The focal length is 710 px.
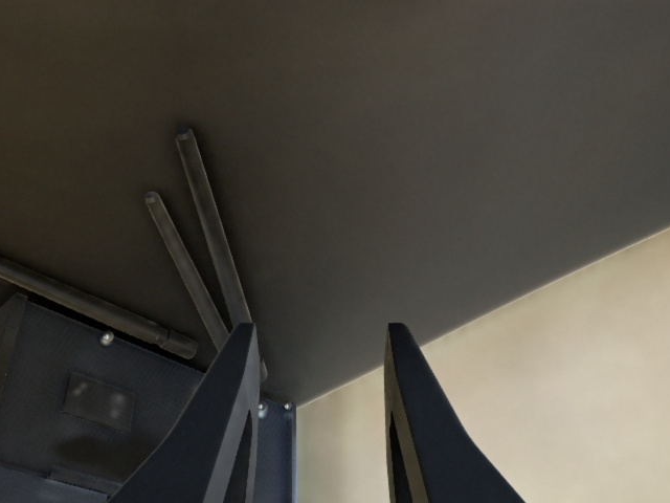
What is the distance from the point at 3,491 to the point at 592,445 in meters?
0.294

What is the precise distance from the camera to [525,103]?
302mm

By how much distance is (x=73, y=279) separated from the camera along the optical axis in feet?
1.281

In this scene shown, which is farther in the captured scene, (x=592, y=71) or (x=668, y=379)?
(x=668, y=379)

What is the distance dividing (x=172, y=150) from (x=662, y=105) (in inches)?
8.45

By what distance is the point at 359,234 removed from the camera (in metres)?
0.366

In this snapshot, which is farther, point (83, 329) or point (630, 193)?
point (83, 329)

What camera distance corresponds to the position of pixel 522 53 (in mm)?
283

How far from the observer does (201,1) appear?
0.263m

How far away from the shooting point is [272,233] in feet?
1.194

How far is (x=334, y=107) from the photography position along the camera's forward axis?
30.2cm

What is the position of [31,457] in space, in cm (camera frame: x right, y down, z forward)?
(-14.7, 10.0, 34.3)

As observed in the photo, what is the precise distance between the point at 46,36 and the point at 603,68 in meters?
0.221

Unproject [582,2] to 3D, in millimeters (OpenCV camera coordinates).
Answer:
(93, -93, 266)

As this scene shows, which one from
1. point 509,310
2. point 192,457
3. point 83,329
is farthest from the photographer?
point 509,310

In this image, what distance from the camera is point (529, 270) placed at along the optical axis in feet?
1.285

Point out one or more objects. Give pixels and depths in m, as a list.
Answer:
- thin dark rod [195, 182]: 0.323 m

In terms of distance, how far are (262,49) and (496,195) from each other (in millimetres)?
136
